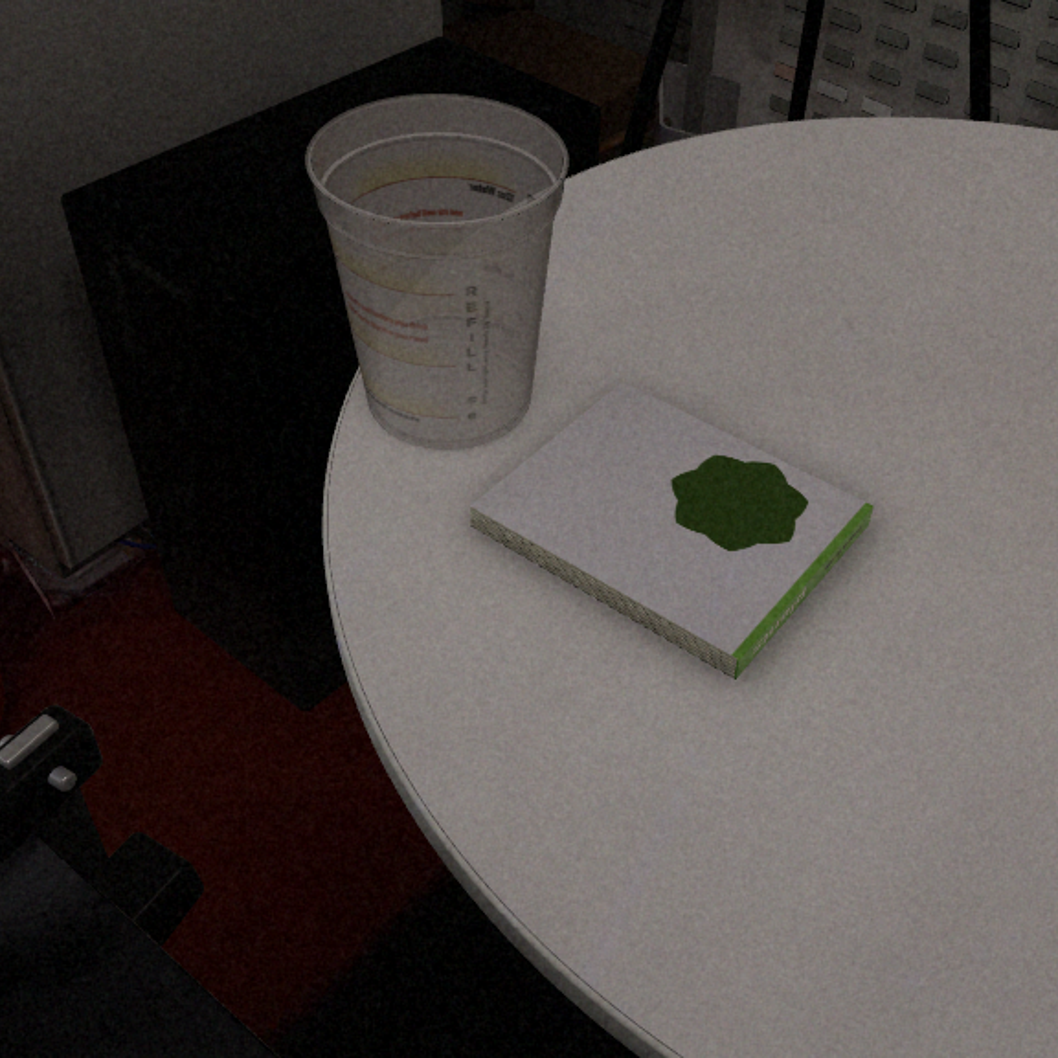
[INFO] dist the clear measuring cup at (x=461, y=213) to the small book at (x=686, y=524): 6.3 inches
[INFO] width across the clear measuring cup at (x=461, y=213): 3.1 inches
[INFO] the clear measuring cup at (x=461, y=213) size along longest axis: 5.3 inches
